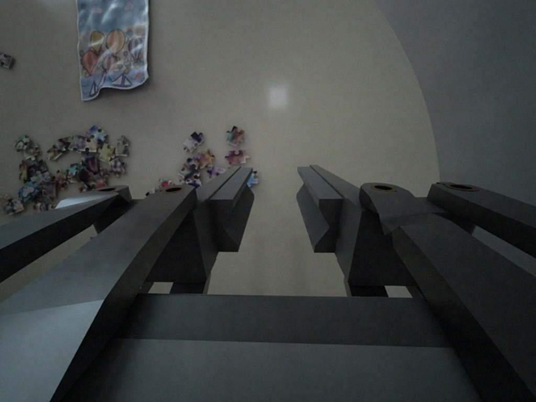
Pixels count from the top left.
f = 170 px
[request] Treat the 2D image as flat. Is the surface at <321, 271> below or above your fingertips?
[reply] Below.
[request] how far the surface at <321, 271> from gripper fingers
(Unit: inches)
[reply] 5.1 inches.
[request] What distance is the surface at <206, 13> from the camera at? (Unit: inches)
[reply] 7.8 inches.
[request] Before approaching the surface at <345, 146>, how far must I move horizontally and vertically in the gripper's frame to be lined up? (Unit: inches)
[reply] 3.0 inches right; 0.6 inches up.
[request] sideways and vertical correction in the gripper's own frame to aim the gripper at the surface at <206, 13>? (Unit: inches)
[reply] 3.2 inches left; 6.3 inches up.
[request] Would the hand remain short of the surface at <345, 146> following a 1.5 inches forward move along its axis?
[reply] Yes.
